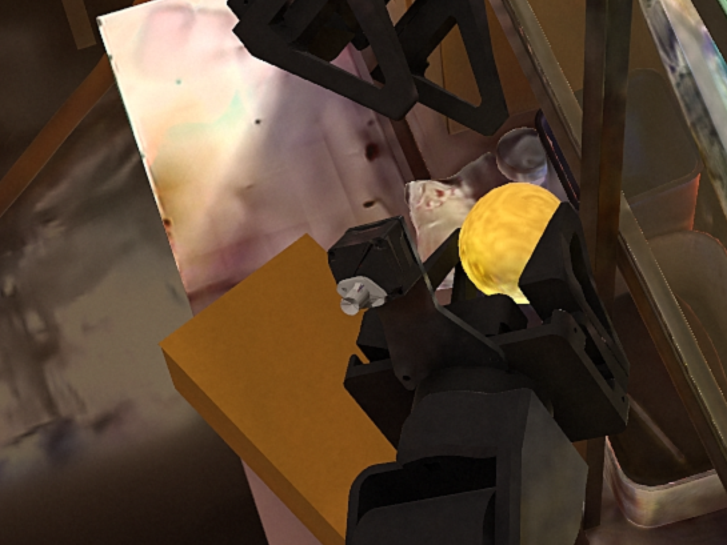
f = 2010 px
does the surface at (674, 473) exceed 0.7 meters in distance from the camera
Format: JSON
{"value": true}
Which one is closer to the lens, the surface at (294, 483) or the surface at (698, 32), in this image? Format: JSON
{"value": "surface at (698, 32)"}
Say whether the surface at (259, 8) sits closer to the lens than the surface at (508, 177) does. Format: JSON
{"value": true}
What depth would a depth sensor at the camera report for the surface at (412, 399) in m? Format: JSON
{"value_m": 0.82}
